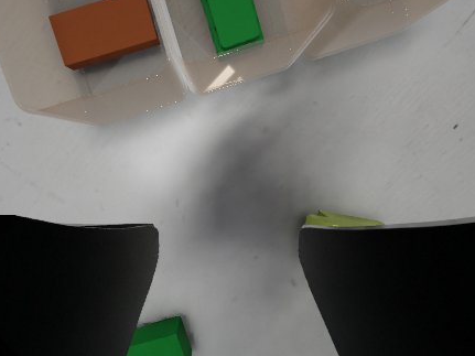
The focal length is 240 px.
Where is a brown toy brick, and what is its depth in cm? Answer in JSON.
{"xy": [110, 17], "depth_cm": 15.2}
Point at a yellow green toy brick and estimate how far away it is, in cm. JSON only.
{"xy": [327, 215], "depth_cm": 17.0}
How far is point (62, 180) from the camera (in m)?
0.182
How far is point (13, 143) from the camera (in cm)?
17.9
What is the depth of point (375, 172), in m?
0.179
